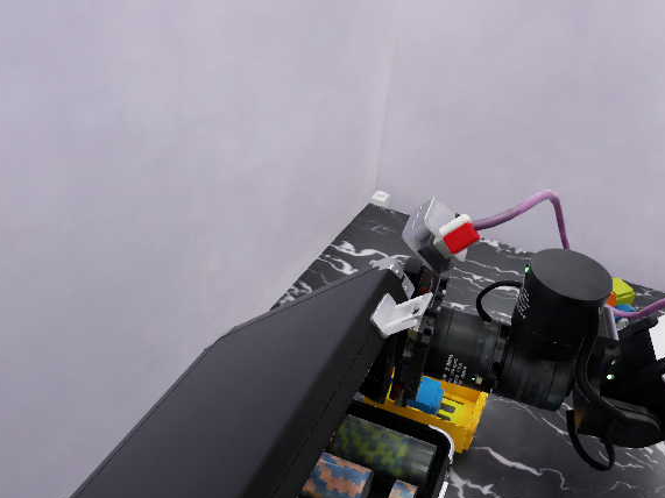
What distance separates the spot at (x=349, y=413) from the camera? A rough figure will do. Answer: Its depth is about 55 cm.
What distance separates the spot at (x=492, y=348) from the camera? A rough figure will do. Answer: Its depth is about 46 cm.
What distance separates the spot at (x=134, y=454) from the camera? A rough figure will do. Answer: Its depth is about 43 cm.
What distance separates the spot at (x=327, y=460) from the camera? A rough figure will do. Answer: Its depth is about 49 cm.
